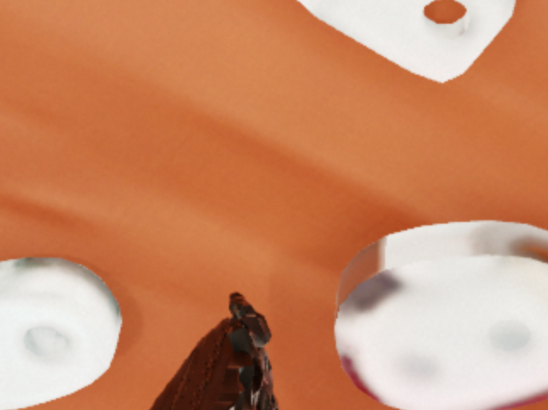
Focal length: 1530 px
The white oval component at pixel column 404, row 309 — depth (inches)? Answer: 6.0 inches
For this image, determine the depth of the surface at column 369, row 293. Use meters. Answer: 0.150 meters
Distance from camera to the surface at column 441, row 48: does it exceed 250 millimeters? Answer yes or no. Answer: no
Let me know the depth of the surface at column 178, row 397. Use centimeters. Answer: 12.8 centimeters
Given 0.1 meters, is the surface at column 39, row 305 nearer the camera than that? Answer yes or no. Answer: no
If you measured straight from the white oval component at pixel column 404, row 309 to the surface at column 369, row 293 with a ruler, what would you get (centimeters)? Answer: 0.4 centimeters
